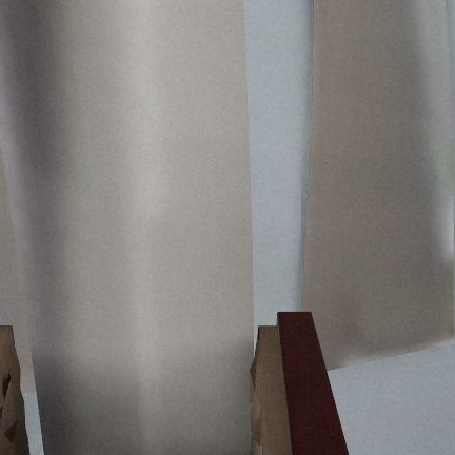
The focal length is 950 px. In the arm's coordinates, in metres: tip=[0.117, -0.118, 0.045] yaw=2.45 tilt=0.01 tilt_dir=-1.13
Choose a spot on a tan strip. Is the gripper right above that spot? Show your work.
Tan strip: at (401, 299)
Spot straight below the gripper: (179, 34)
Error right in the image ≈ 0.055 m
Error up in the image ≈ -0.068 m
Image right, in the arm's axes = (cos(yaw), sin(yaw)) = (cos(2.45), sin(2.45)) = (-0.770, 0.638)
Image up, in the arm's axes = (-sin(yaw), cos(yaw)) = (-0.638, -0.770)
Move = error right * image right + error up * image up = 0.055 * (-0.770, 0.638) + (-0.068) * (-0.638, -0.770) = (0.001, 0.087) m
Goal = tip + move = (0.117, -0.118) + (0.001, 0.087) = (0.118, -0.031) m
Distance to move = sqrt(0.001^2 + 0.087^2) = 0.087 m
Lined up (within 0.02 m)? 0.087 >= 0.02, so no
